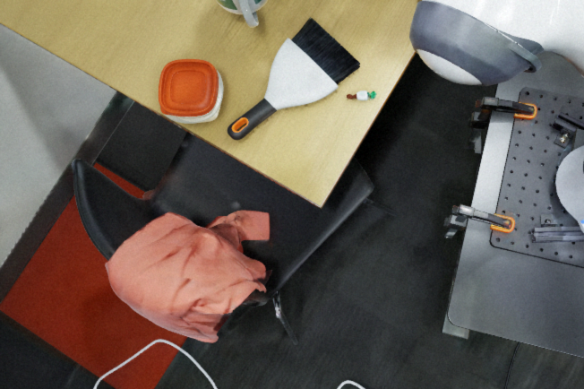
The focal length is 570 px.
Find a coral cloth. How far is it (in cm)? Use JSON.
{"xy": [191, 257], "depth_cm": 106.5}
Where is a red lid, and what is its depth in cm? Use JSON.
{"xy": [179, 78], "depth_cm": 109.6}
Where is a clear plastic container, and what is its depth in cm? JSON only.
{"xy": [210, 116], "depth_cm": 109.4}
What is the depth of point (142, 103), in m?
1.180
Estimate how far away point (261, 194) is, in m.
1.416
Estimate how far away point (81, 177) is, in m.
1.106
